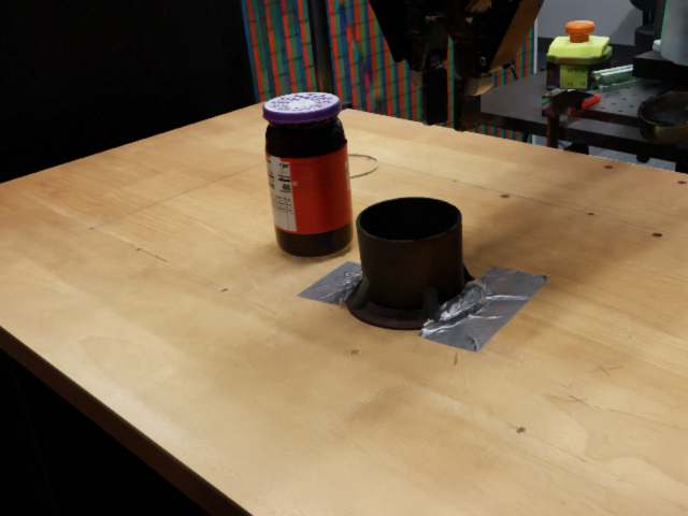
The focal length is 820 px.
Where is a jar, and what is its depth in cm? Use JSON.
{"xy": [324, 200], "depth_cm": 69.1}
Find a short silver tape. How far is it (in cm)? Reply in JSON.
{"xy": [339, 287], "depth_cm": 66.5}
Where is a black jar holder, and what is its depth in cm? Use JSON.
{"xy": [420, 275], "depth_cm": 59.2}
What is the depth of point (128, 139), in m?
1.203
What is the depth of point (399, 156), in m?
0.948
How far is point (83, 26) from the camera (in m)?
1.102
